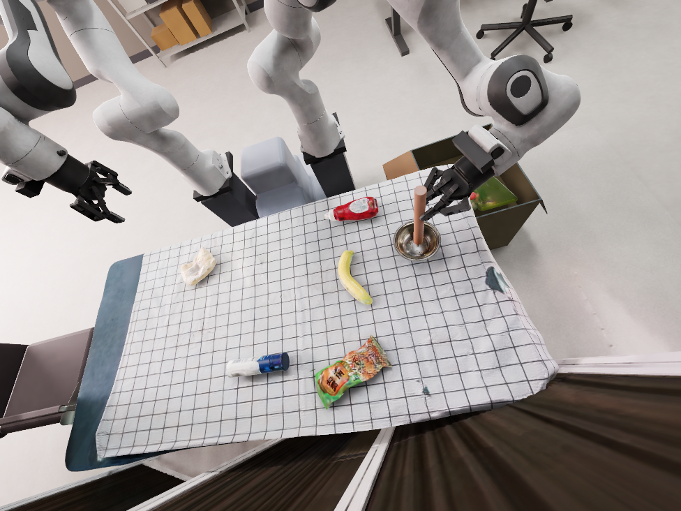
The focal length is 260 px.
(1) Tell me: the yellow banana near (x=352, y=285) or the reddish-brown rod near (x=420, y=208), which is nearer the camera? Reply in plain English.
Solution: For the yellow banana near (x=352, y=285) versus the reddish-brown rod near (x=420, y=208), closer to the camera is the reddish-brown rod.
(2) distance camera the point at (x=494, y=83)
(in centimetres) Reply in plain English.
Solution: Seen from the camera, the point at (x=494, y=83) lies at a depth of 45 cm.
(3) Which of the point at (x=346, y=493) and the red bottle near (x=351, y=211) is at the greater distance from the camera? Reply in plain English.
Solution: In this photo, of the point at (x=346, y=493) and the red bottle near (x=351, y=211), the more distant one is the red bottle near (x=351, y=211).
(4) Quick one: the point at (x=147, y=495) nearer the lens than the point at (x=505, y=461)?
Solution: Nope
(5) What's the camera's distance to the point at (x=234, y=419)? (in centimetres) Reply in plain English.
Solution: The camera is separated from the point at (x=234, y=419) by 72 cm.
(6) Tell me the distance between the red bottle near (x=351, y=211) and the yellow banana near (x=352, y=285). (in centimetres) Reply in plain English.
Solution: The yellow banana near (x=352, y=285) lies at a distance from the red bottle near (x=351, y=211) of about 25 cm.
(7) The point at (x=160, y=369) is how far from the camera? (in centimetres) Reply in plain English.
Solution: Judging by eye, the point at (x=160, y=369) is 84 cm from the camera.
